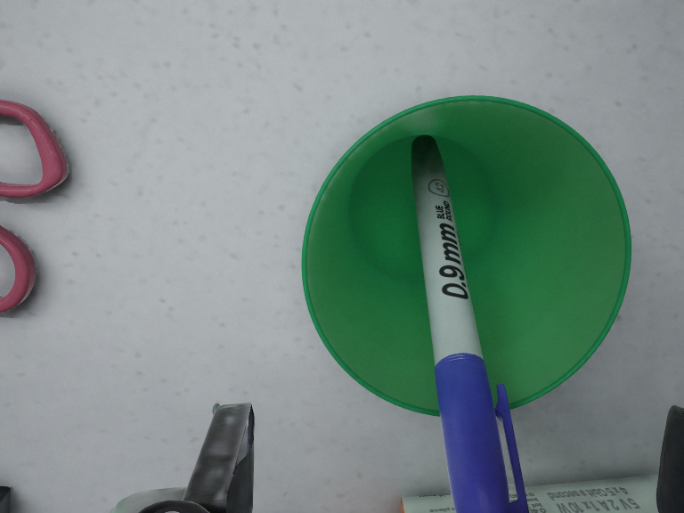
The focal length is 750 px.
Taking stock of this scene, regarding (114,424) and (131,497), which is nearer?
(131,497)

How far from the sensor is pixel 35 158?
24.4 cm

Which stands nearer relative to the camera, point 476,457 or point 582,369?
point 476,457

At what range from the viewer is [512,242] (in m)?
0.237

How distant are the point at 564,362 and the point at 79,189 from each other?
162 millimetres

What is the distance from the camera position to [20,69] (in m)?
0.237

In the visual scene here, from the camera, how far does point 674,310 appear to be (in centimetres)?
26.3

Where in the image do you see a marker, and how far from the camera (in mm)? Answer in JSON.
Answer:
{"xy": [438, 239], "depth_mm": 205}

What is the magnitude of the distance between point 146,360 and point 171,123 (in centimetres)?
8.3

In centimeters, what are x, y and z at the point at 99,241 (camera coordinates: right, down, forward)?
(-8.1, -0.5, 25.1)

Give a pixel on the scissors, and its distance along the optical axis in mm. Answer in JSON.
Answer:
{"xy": [51, 171], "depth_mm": 236}

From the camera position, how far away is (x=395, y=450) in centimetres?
27.2

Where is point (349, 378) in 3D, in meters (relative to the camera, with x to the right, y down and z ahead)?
(0.003, 0.043, 0.265)

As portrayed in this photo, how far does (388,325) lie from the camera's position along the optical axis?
0.725 feet

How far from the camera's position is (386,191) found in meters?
0.248

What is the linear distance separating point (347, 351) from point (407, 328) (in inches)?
1.60

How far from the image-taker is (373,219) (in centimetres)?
25.0
